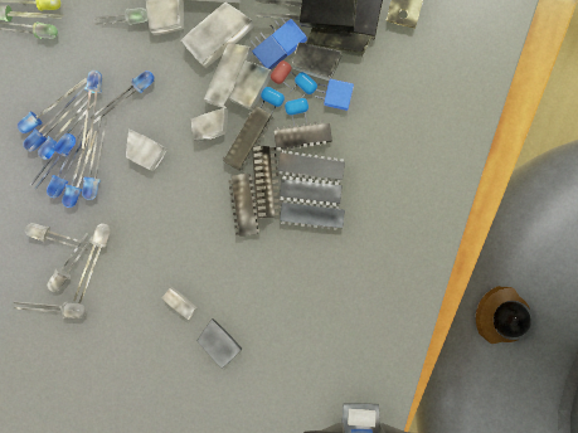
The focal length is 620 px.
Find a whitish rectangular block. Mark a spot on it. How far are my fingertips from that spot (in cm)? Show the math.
Where the fingertips would meet: pixel (360, 426), depth ≈ 22.4 cm
Whitish rectangular block: pixel (219, 79), depth ≈ 24.2 cm
Ahead = object depth − fingertip depth = 24.2 − 22.4 = 1.8 cm
Right of the fingertips ≈ -5.3 cm
Down from the fingertips ≈ -12.8 cm
Straight-line distance = √(ahead² + right² + down²) = √(1.8² + (-5.3)² + (-12.8)²) = 14.0 cm
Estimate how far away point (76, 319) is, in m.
0.248
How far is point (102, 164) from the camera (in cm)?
25.0
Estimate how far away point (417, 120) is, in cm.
24.5
